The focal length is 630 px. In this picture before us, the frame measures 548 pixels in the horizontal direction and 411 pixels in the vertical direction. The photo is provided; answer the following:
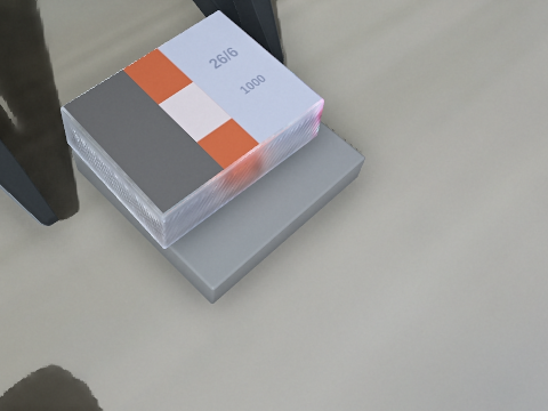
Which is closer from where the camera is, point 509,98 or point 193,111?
point 193,111

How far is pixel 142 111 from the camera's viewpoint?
0.494ft

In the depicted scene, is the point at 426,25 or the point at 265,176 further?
the point at 426,25

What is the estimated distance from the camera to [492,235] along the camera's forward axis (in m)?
0.164

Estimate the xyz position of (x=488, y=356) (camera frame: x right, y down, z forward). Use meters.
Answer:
(0.050, 0.036, 0.149)

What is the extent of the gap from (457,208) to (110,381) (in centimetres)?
9.8

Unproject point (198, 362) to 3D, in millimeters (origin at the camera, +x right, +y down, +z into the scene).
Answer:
(-18, 36, 146)

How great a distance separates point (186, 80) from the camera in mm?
155

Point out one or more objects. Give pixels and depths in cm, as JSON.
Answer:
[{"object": "grey rectangular block", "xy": [230, 238], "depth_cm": 14.9}]

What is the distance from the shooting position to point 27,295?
0.498 ft

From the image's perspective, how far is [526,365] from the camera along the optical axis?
14.8 centimetres

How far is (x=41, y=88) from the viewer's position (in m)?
0.181

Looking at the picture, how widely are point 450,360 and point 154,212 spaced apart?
0.077 metres

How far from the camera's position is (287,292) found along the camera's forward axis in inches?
6.08

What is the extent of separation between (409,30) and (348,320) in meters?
0.096

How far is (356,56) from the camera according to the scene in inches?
7.48

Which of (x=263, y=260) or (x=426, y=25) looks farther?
(x=426, y=25)

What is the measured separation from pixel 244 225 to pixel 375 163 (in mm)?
44
